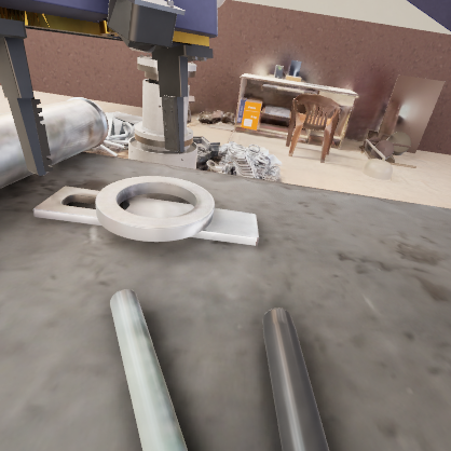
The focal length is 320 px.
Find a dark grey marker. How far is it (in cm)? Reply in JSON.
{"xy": [291, 409], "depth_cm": 11.5}
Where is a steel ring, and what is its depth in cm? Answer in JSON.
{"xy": [134, 186], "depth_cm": 25.9}
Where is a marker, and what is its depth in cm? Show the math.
Pixel: (139, 344)
Edges: (127, 380), (160, 370)
Size in pixels = √((160 − 127)² + (380 − 370)²) = 34 px
Actual size ≈ 1.3 cm
Depth = focal length × actual size / size in pixels = 320 × 1.3 / 34 = 12.2 cm
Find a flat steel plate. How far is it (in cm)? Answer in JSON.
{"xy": [57, 200], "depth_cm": 24.1}
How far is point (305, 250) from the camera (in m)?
0.24
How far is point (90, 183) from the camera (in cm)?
28.9
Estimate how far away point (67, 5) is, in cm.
14.3
